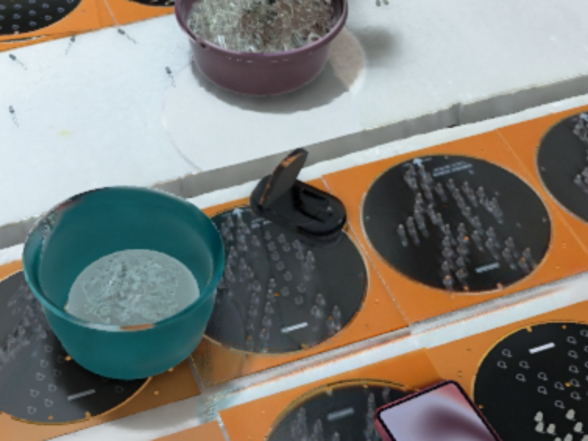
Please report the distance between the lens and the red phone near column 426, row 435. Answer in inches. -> 39.0 inches
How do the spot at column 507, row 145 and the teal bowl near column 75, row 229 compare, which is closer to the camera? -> the teal bowl near column 75, row 229
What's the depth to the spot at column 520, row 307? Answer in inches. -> 44.1 inches
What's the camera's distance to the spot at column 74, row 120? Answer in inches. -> 51.4 inches
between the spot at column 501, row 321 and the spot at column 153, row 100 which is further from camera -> the spot at column 153, row 100
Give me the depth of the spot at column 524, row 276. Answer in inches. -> 44.9 inches
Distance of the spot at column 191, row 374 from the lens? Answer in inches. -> 41.4 inches
